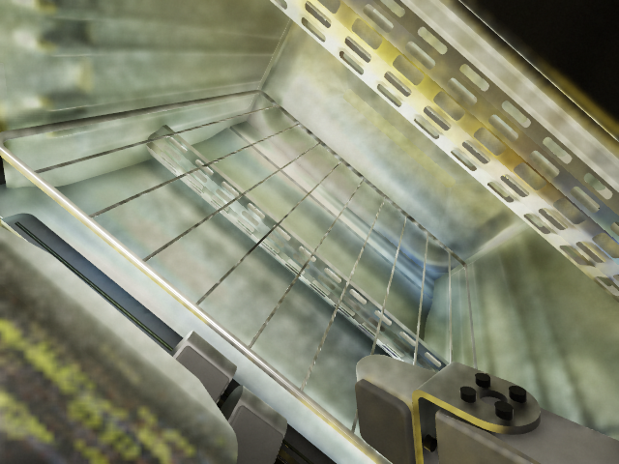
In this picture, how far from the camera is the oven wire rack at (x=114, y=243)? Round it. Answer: The depth is 4 inches.
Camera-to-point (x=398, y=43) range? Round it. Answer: Depth: 5 inches.
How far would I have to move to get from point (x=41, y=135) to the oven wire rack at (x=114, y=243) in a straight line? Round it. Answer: approx 3 inches
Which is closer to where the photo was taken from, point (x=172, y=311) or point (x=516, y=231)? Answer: Point (x=172, y=311) is in front.
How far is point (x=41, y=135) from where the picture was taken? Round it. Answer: 5 inches or so.
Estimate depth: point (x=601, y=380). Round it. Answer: The camera is 5 inches from point (x=601, y=380).
